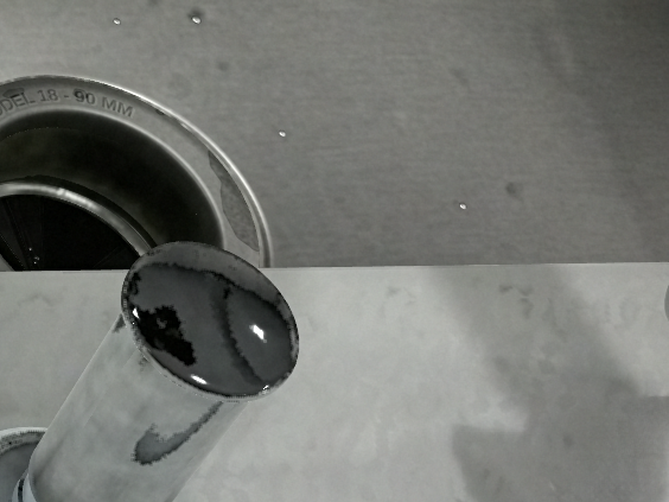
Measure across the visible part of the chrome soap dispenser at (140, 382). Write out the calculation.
Physical span ~ 3.1 cm
Edge pixels: (99, 345), (213, 449)
Apparent span = sqrt((213 - 99)**2 + (449 - 345)**2) = 154 px
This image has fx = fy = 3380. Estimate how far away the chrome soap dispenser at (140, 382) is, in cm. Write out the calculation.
Depth = focal length * physical span / apparent span = 3380 * 3.1 / 154 = 68.0 cm
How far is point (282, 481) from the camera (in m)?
0.750
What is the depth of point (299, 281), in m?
0.789
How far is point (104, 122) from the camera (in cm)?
116.3
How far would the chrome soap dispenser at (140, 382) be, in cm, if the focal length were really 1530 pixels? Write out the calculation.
Depth = focal length * physical span / apparent span = 1530 * 3.1 / 154 = 30.8 cm
